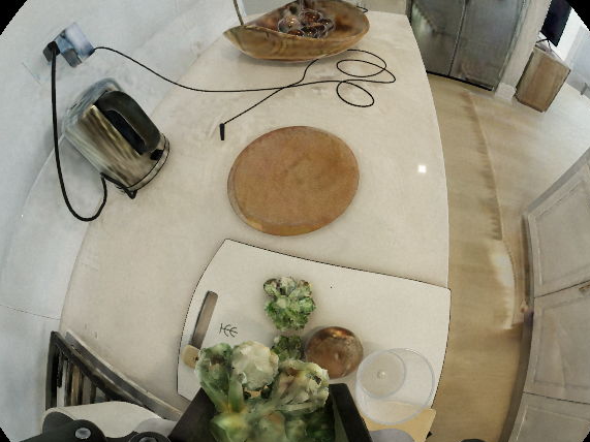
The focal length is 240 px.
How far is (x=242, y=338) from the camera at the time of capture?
0.251 meters

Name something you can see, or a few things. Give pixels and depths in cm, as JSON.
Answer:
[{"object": "broccoli floret", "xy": [295, 303], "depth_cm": 23.4}, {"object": "brown basket", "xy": [256, 44], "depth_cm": 44.2}, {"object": "black cable", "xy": [222, 126], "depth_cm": 40.3}, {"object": "steel electric kettle", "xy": [111, 112], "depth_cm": 26.6}, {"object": "round brown trivet", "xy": [311, 167], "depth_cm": 33.9}]

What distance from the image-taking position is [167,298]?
293 millimetres

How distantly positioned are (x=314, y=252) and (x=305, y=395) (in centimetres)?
23.2

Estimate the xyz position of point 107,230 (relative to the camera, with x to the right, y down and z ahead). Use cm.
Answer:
(-35.0, 1.4, 36.5)

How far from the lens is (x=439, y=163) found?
0.318m

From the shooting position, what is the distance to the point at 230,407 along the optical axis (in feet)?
0.194

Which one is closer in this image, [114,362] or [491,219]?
[114,362]

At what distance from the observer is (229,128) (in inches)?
16.17

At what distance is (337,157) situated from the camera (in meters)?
0.340

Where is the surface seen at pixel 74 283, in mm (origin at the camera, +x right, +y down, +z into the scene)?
(-433, 116, 332)

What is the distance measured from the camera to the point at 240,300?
270 millimetres

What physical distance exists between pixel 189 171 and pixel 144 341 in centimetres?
27.7

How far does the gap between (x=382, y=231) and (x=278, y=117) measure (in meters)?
0.264

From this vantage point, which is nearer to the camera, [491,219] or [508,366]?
[508,366]

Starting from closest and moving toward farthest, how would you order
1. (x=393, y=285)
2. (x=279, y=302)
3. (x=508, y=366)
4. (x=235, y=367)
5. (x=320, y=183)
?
1. (x=235, y=367)
2. (x=279, y=302)
3. (x=393, y=285)
4. (x=320, y=183)
5. (x=508, y=366)

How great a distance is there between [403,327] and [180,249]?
306 millimetres

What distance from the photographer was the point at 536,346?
2.204 feet
